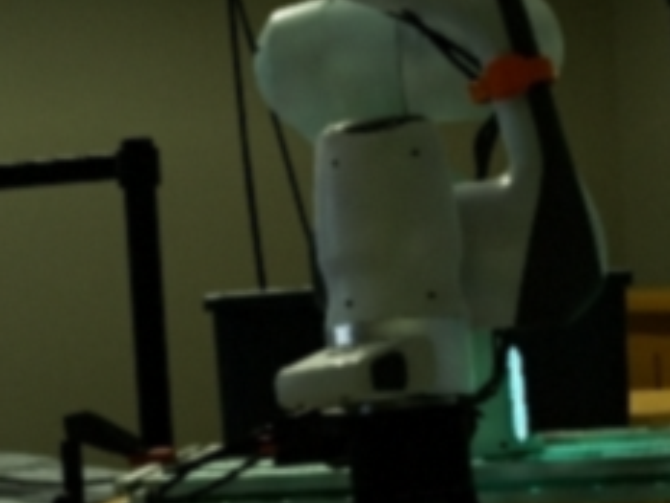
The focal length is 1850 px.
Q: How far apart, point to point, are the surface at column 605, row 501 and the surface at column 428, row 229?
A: 45.2 centimetres
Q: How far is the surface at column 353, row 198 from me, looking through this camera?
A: 109.1 centimetres
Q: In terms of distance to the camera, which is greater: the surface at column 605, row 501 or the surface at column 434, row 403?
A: The surface at column 605, row 501
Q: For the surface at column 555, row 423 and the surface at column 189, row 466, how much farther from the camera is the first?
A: 72.6 centimetres
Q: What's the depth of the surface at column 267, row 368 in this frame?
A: 184.1 centimetres
